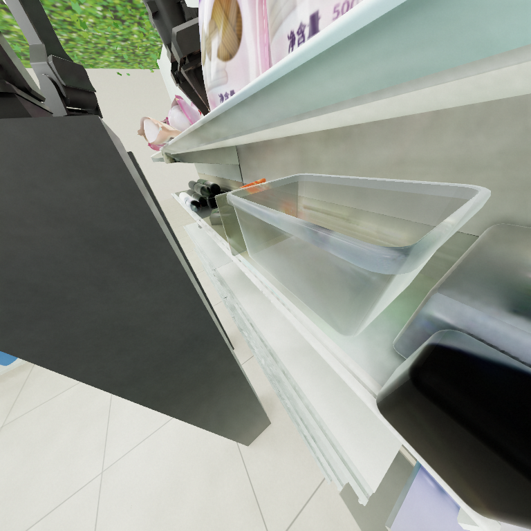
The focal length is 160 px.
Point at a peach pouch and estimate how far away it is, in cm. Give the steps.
Position in the image: (151, 127)
Edges: (154, 144), (162, 122)
Size in the image = √((162 - 154)² + (144 - 122)²) = 23 px
Physical size ≈ 5.2 cm
Distance = focal length × physical size / size in the image = 160 × 5.2 / 23 = 36.2 cm
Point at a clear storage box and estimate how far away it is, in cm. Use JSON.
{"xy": [385, 225], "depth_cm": 30.8}
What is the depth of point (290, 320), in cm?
27.1
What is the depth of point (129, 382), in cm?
19.9
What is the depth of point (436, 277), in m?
0.302
